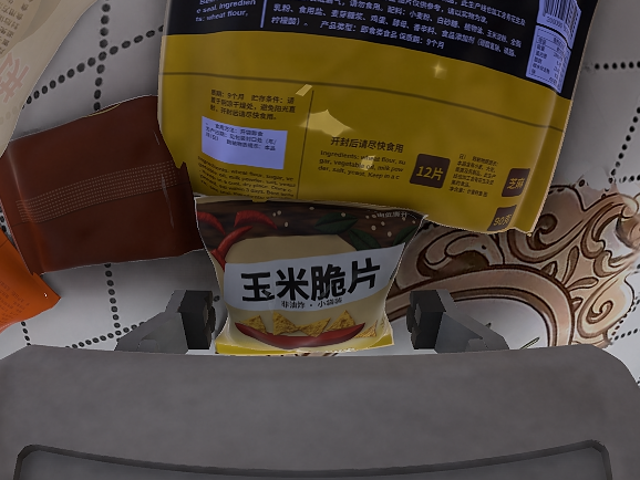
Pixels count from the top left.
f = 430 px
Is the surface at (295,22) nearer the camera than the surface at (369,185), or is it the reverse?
surface at (295,22)
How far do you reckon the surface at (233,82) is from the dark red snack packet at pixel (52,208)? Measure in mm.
86
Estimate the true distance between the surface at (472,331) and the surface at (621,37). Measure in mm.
143
